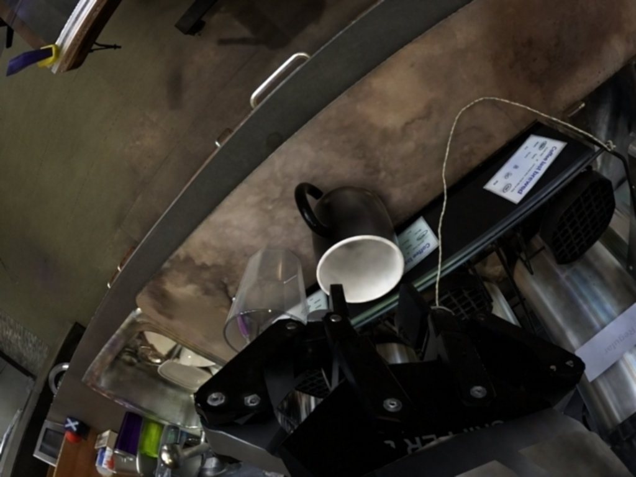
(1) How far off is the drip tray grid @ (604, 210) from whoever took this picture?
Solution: 23.1 cm
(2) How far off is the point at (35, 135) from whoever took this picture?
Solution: 97.4 cm
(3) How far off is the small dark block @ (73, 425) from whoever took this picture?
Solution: 88.1 cm
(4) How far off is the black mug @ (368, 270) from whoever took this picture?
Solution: 32.5 cm
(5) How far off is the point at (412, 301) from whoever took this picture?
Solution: 14.5 cm
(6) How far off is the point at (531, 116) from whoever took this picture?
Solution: 27.7 cm
